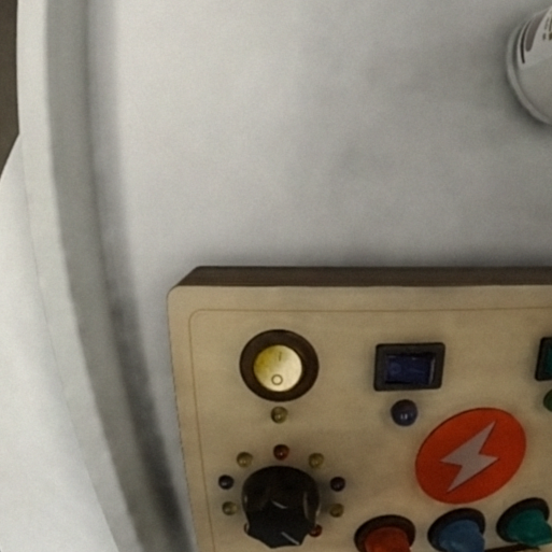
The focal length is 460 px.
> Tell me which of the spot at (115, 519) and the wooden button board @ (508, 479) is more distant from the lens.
spot at (115, 519)
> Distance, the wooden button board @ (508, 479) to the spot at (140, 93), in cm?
18.7
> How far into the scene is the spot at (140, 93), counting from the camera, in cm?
14.7
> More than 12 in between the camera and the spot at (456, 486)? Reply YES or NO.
NO
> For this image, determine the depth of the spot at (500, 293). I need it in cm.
12.6
